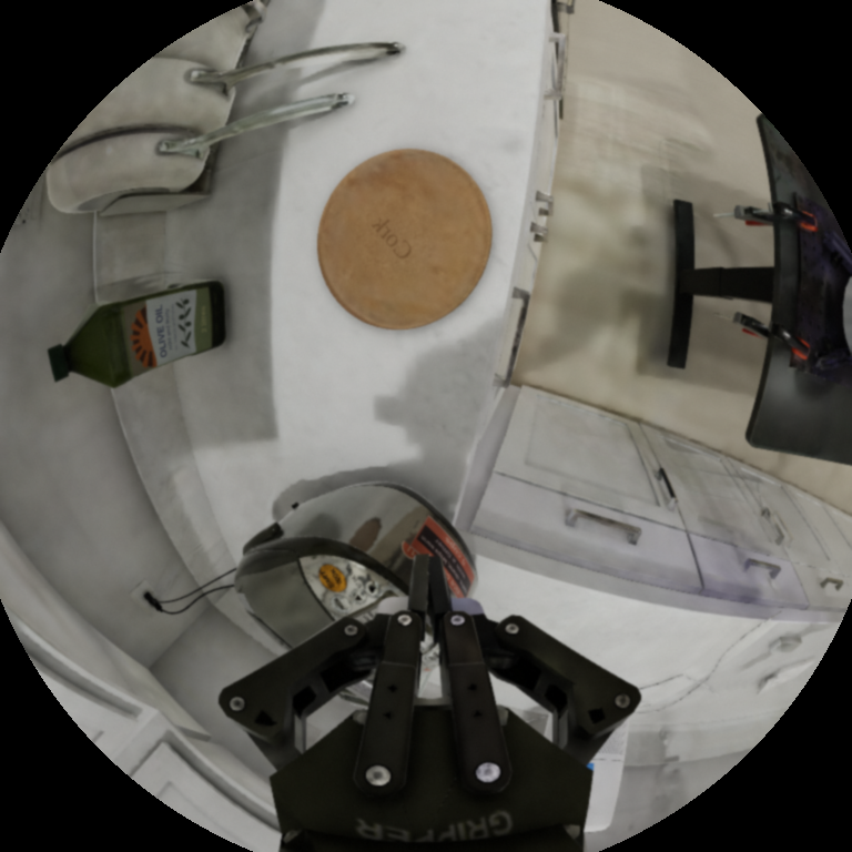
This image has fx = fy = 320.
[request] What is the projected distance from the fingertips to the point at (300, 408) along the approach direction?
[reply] Roughly 28.1 cm.
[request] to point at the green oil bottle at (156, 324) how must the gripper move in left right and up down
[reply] 34.2 cm left, 15.2 cm up.
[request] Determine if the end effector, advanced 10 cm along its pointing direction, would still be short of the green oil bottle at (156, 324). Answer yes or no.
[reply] Yes.
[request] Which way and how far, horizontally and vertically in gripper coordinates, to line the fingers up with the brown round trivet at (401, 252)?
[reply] 2.4 cm left, 18.9 cm up.
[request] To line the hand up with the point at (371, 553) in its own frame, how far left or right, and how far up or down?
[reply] 5.0 cm left, 7.4 cm down.
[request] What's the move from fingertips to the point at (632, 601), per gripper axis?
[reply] 29.6 cm right, 22.9 cm down, 13.8 cm forward.
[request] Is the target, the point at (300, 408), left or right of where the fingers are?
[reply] Left.
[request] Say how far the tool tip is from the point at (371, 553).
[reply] Roughly 13.6 cm.
